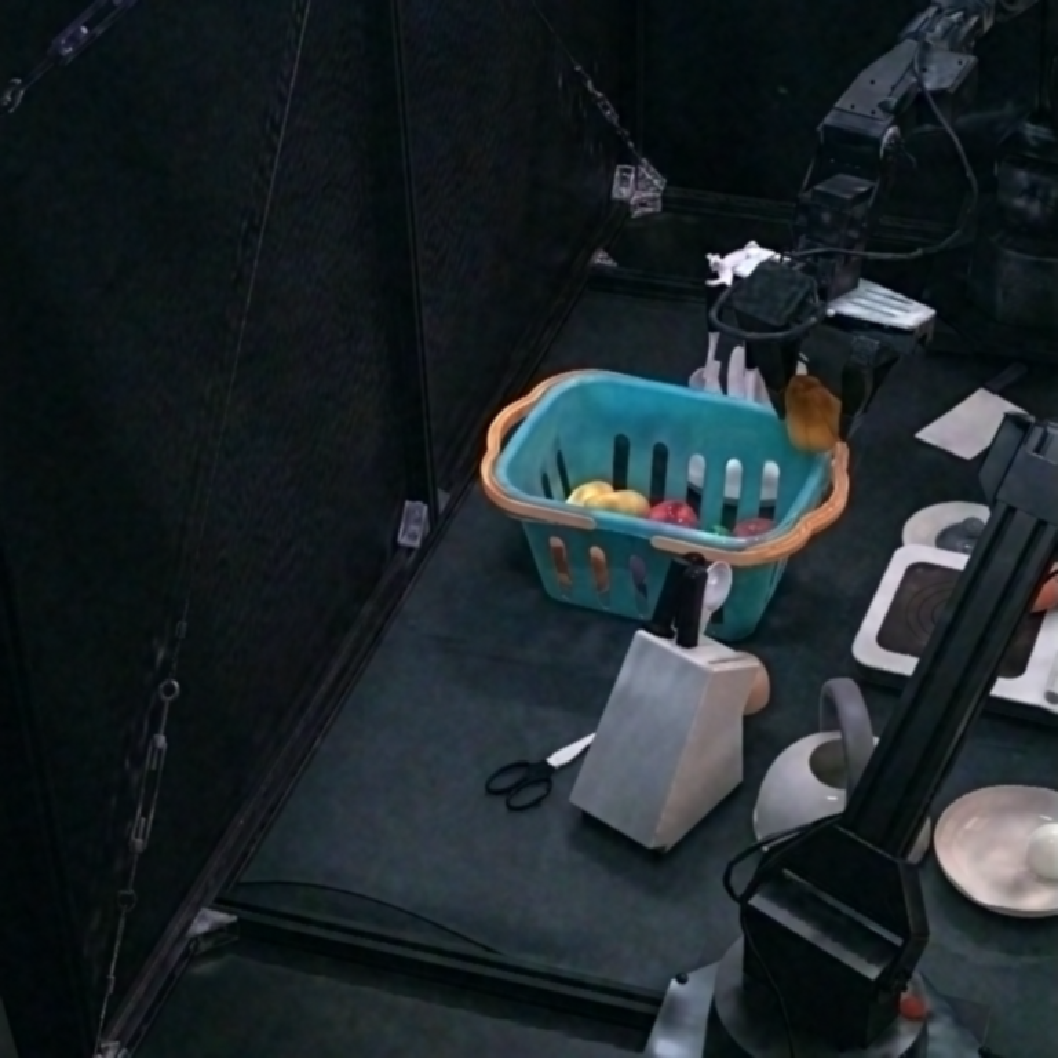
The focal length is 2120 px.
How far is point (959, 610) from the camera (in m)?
1.203
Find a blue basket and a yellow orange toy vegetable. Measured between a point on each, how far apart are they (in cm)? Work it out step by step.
Blue basket: pixel (704, 419), depth: about 170.6 cm
Yellow orange toy vegetable: pixel (818, 412), depth: about 157.7 cm
Offset across the image: about 7.4 cm
Depth offset = 170.6 - 157.7 = 12.9 cm
Distance = sqrt(offset across the image^2 + depth offset^2) = sqrt(7.4^2 + 12.9^2) = 14.9 cm
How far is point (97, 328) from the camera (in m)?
1.200
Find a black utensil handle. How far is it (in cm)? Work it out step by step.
Pixel: (671, 594)
Opposite edges: (655, 636), (689, 562)
Size in the image = sqrt((689 - 655)^2 + (636 - 562)^2) = 81 px
True size: about 5.6 cm
Distance from the camera = focal length * true size / size in the image = 2120 * 5.6 / 81 = 146.6 cm
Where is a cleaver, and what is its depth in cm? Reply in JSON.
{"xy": [965, 427], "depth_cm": 186.7}
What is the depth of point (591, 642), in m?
1.664
